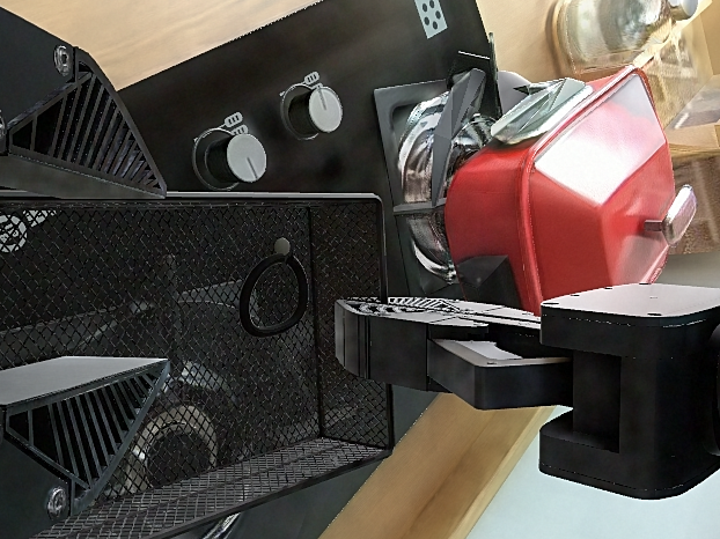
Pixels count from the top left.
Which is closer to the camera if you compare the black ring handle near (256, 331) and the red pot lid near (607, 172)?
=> Between the black ring handle near (256, 331) and the red pot lid near (607, 172), the one that comes first in depth is the black ring handle.
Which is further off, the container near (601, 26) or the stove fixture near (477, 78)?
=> Between the stove fixture near (477, 78) and the container near (601, 26), the one that lies farther from the camera is the container.
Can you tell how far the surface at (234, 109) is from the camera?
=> The depth of the surface at (234, 109) is 618 mm.
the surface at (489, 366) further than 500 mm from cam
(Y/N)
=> N
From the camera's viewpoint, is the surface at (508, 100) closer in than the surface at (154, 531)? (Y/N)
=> N
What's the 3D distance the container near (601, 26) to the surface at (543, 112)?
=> The surface at (543, 112) lies at a distance from the container near (601, 26) of about 305 mm.
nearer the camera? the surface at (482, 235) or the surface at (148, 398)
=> Of the surface at (148, 398) and the surface at (482, 235), the one nearer the lens is the surface at (148, 398).
